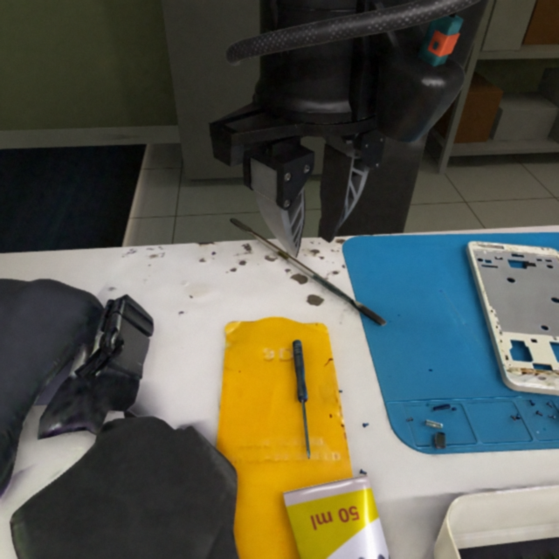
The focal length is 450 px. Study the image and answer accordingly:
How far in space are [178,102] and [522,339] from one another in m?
1.723

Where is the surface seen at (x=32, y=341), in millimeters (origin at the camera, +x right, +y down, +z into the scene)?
(-145, 36, 267)

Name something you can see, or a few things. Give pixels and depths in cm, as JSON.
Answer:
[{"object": "small screwdriver", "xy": [300, 385], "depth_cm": 27.4}, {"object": "blue silicone mat", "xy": [447, 362], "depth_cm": 29.8}]

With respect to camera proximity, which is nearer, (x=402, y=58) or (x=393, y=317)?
(x=402, y=58)

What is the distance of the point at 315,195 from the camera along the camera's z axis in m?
1.995

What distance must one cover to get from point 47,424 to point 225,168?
1.826m

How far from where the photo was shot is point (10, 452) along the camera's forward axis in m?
0.235

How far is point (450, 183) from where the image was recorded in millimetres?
2086

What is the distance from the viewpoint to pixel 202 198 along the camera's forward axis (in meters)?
1.961

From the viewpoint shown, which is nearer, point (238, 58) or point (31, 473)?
point (238, 58)

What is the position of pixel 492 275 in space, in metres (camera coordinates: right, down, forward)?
(0.166, -0.003, 0.354)

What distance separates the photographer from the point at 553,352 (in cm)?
29.8

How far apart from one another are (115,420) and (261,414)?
0.271 feet

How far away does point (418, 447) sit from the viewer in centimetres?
25.2

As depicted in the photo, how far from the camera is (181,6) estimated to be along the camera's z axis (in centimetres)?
155.2

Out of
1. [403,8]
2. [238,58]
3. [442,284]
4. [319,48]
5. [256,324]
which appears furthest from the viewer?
[442,284]

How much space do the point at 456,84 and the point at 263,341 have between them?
18.9 centimetres

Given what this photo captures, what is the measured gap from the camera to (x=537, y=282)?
34.9 centimetres
